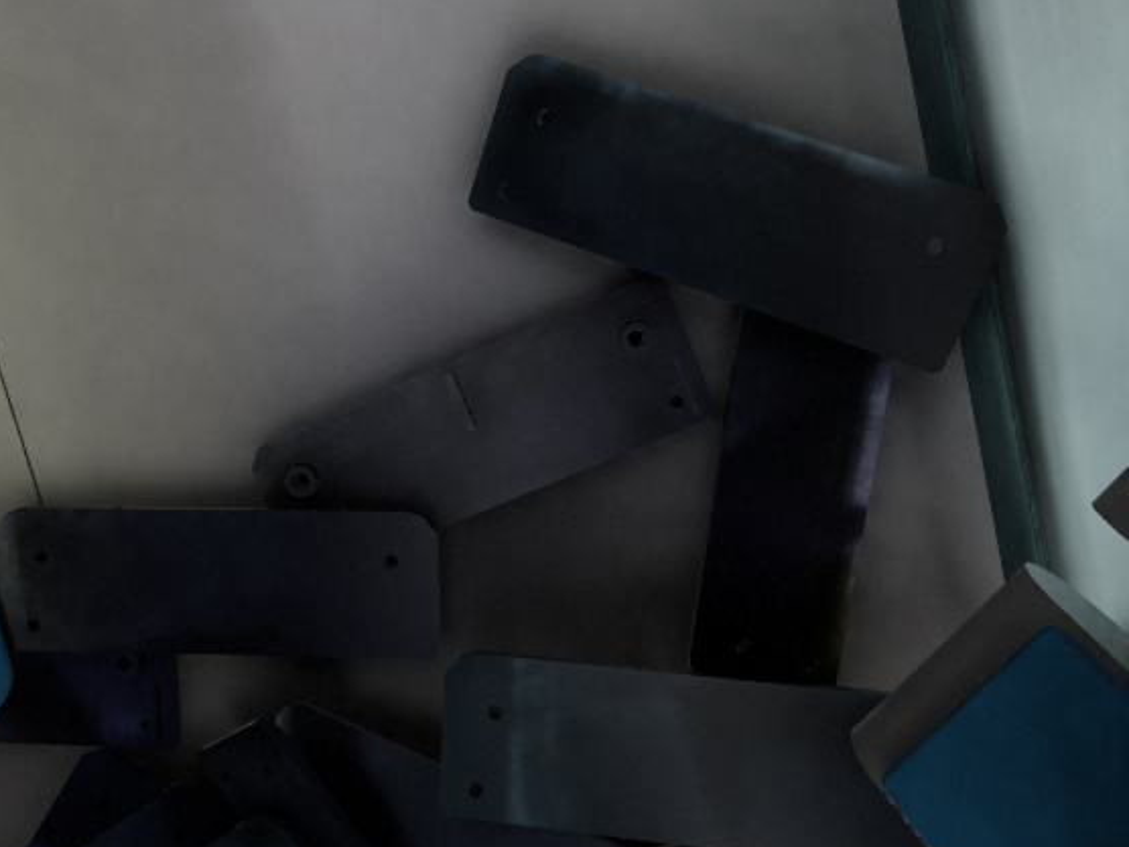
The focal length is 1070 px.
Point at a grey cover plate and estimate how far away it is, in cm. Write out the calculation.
Location: (701, 760)
Opposite edges: (688, 846), (710, 672)
Apparent size = sqrt((710 - 688)**2 + (846 - 672)**2) = 175 px
Physical size ~ 2.9 cm
Depth = focal length * physical size / apparent size = 1070 * 2.9 / 175 = 17.7 cm
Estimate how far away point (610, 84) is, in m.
0.18
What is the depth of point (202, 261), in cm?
20.1
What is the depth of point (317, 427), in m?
0.20
